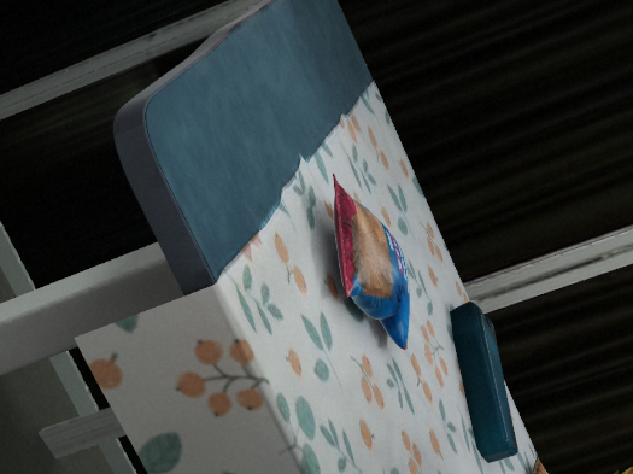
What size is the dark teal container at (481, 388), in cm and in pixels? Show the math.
Real size ≈ 18.0 cm
Opposite edges: (467, 302), (499, 460)
Apparent size = √((499 - 467)² + (460 - 302)²) = 161 px
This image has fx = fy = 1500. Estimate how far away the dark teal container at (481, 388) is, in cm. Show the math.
Depth = focal length · real size / apparent size = 1500 · 18.0 / 161 = 167.7 cm
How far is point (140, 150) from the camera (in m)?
1.01
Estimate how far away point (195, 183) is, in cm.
105.8
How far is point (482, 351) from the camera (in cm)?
158.9
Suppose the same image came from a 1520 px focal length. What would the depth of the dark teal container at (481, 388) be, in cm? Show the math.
Depth = focal length · real size / apparent size = 1520 · 18.0 / 161 = 169.9 cm
